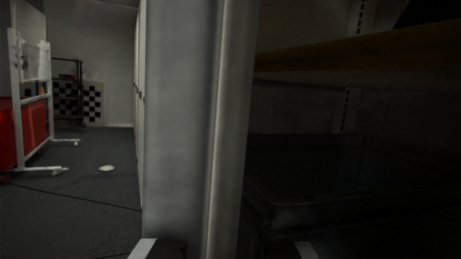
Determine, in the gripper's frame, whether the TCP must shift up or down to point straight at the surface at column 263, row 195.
Down.
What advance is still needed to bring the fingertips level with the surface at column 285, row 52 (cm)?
19.7 centimetres.
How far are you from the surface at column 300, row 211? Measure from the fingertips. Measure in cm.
26.5 centimetres.
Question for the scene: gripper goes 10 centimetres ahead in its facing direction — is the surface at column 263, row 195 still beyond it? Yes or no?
Yes.
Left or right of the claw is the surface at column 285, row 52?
Right.
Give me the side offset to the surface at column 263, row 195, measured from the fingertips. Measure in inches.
Right by 1.7 inches.
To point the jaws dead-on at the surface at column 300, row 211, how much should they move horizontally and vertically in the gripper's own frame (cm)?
Right by 9.0 centimetres, then down by 8.4 centimetres.
